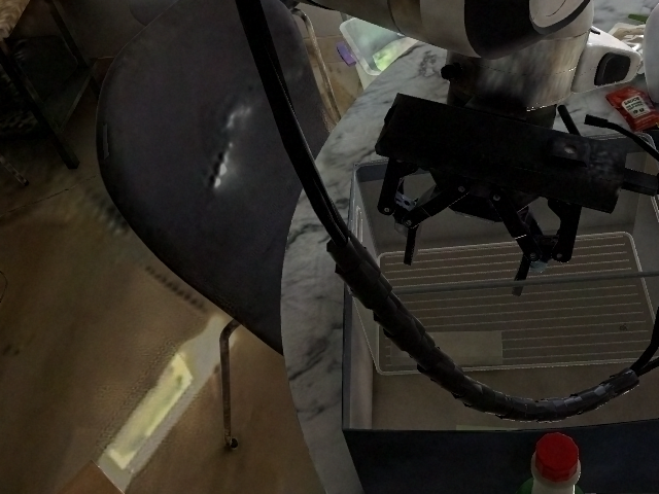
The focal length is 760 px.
Give me the direct distance from the red sachet located at (639,109) to the surface at (295,33).
Approximately 58.3cm.
Give me the direct distance from the chair located at (303,15) to the surface at (251,78).
Approximately 63.0cm.
Give me the direct distance from the surface at (638,459) to the surface at (462,482).
Approximately 12.6cm.
Give me the direct distance from the surface at (566,142) to the surface at (81,51).
Approximately 207.9cm.
farther from camera: the surface at (295,33) or the chair located at (303,15)?
The chair located at (303,15).
Need to know how much deeper the surface at (81,51) is than the surface at (251,78).
Approximately 108.1cm.
